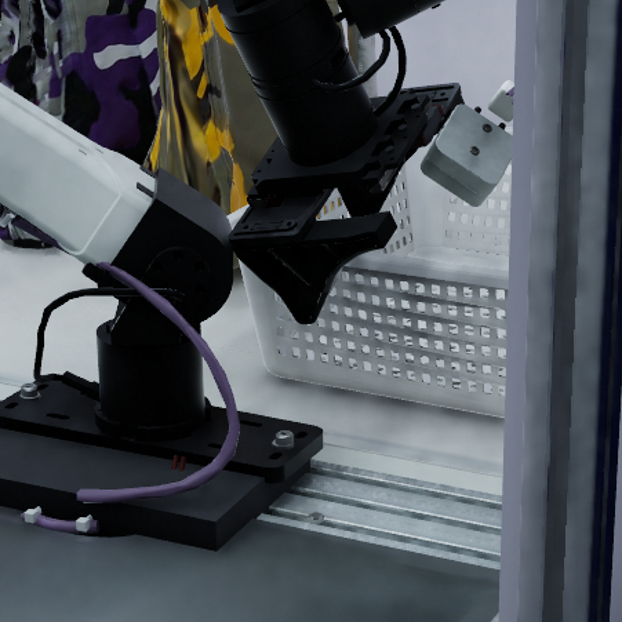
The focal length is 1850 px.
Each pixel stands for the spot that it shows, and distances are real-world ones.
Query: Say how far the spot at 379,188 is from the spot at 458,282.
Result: 109 millimetres
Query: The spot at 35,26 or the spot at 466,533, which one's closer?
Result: the spot at 466,533
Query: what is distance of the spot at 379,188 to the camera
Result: 1038 millimetres
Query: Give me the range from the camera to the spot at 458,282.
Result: 1120 millimetres
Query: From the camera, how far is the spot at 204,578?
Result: 978 millimetres
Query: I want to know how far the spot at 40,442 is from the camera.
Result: 1102 millimetres
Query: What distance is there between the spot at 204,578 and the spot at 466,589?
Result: 138 millimetres
